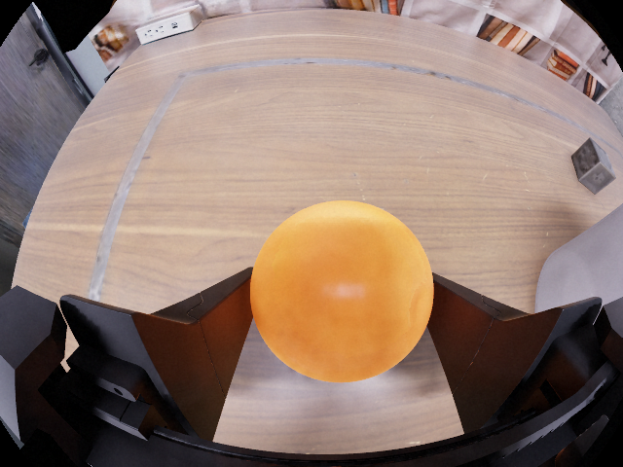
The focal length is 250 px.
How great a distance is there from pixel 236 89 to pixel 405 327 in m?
0.29

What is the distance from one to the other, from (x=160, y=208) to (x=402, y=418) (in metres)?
0.25

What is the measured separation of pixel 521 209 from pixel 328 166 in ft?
0.66

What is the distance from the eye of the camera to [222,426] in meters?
0.13

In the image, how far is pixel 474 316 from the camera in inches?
2.56

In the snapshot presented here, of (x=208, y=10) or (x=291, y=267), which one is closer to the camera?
(x=291, y=267)

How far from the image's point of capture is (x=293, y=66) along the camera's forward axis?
0.27m

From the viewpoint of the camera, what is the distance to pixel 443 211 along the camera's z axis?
189 mm

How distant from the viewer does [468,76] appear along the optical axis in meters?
0.28

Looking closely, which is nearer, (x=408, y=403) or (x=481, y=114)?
(x=408, y=403)

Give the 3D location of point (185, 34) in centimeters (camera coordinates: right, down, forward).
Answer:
(-25.8, -40.8, 35.1)

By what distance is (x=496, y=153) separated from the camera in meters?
0.22

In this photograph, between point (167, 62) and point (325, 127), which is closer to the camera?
point (325, 127)

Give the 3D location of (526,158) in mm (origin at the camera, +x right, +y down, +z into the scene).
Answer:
(266, -93, 219)

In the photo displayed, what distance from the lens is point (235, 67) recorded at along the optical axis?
275mm

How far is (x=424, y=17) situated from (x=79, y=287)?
0.74 meters

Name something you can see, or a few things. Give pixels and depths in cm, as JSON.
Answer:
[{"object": "orange sphere", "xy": [332, 266], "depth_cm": 6.8}, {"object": "dark gray block", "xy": [585, 165], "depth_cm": 19.4}]

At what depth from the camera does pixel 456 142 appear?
8.69 inches
